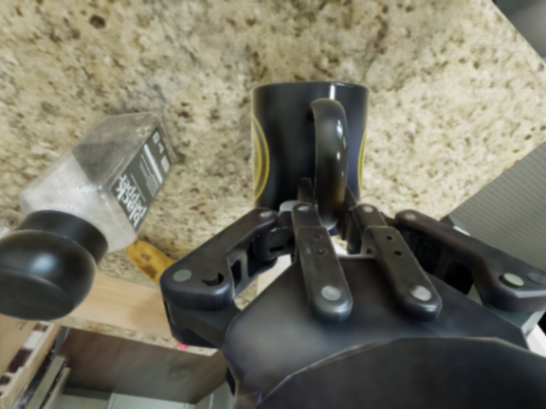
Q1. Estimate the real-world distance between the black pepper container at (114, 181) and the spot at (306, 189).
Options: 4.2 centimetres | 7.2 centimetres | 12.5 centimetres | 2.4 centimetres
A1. 12.5 centimetres

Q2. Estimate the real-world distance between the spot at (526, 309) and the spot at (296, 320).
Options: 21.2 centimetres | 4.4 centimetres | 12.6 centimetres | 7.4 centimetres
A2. 7.4 centimetres

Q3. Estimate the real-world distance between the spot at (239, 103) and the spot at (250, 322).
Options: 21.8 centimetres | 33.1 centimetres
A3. 21.8 centimetres

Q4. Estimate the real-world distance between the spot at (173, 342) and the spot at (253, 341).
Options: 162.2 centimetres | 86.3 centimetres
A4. 86.3 centimetres

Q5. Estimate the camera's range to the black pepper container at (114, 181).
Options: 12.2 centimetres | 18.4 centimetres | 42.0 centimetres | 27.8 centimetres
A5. 18.4 centimetres

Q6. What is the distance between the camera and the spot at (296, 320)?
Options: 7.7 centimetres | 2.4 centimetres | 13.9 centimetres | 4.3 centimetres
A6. 7.7 centimetres

